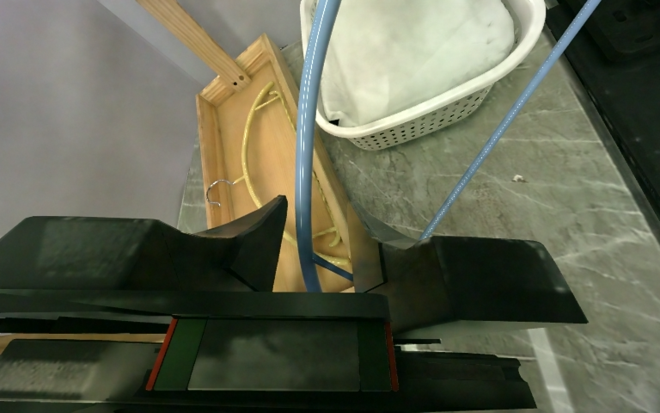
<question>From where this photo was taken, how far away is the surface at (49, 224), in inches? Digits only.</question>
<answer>1.3</answer>
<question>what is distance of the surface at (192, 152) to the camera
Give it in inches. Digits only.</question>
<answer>21.8</answer>
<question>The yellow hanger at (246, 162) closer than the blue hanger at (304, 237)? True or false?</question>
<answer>False</answer>
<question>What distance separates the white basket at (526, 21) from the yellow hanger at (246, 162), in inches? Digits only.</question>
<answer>15.6</answer>
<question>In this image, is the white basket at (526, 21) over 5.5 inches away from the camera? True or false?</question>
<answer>True</answer>
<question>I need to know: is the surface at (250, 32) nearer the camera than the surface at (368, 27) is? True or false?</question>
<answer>False</answer>
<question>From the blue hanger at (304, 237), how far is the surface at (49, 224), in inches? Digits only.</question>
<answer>4.2</answer>
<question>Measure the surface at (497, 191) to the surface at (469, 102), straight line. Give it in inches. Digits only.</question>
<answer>4.1</answer>
